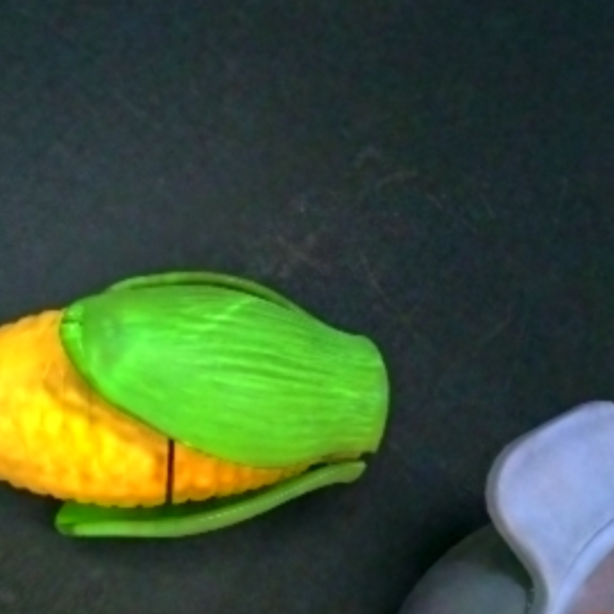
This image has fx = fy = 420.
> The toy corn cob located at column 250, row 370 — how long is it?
5.7 cm, roughly.
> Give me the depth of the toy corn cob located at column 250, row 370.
Around 6.6 cm.
